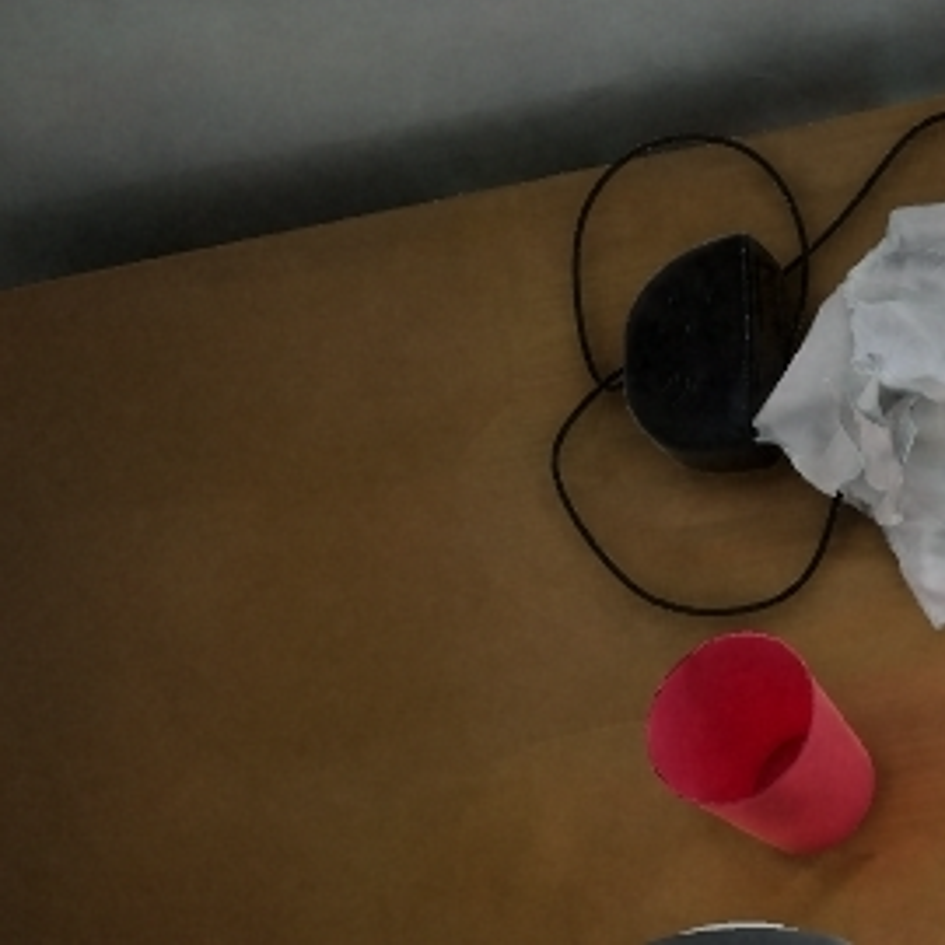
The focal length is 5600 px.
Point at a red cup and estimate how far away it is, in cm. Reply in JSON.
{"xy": [782, 761], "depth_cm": 234.8}
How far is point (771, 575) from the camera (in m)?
2.39
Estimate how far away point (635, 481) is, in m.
2.44
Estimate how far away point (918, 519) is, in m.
2.36
